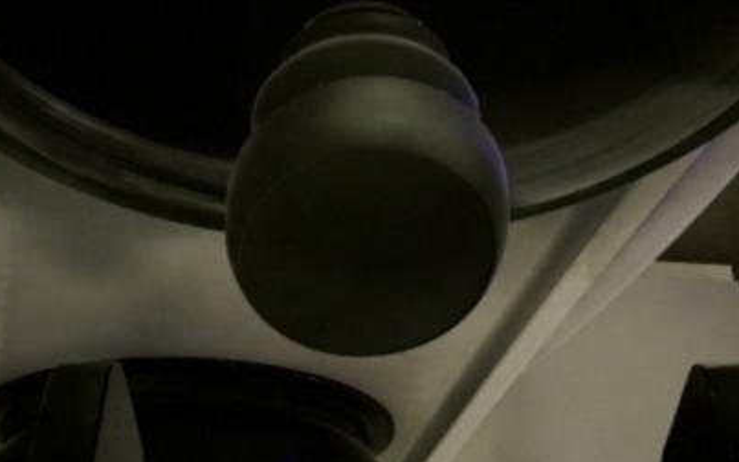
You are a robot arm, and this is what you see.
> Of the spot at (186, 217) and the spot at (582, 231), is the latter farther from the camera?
Yes
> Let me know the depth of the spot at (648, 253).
0.549 m
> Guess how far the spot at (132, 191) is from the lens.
0.201 m
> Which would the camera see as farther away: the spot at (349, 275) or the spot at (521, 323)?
The spot at (521, 323)
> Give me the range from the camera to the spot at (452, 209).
0.118 m
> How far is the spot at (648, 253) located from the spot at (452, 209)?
0.451 m
